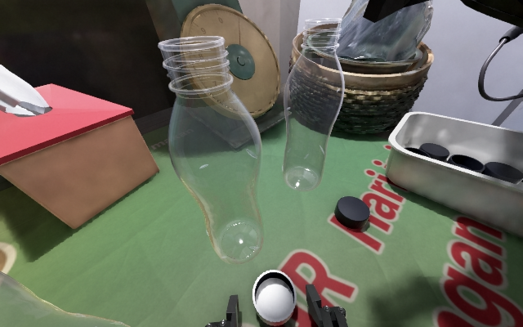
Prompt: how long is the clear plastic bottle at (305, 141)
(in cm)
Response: around 19.9 cm

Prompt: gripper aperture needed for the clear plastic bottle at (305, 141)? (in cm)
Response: Something like 6.3 cm.

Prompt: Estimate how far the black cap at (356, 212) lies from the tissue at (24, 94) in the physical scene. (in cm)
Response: Straight line: 44.3 cm.

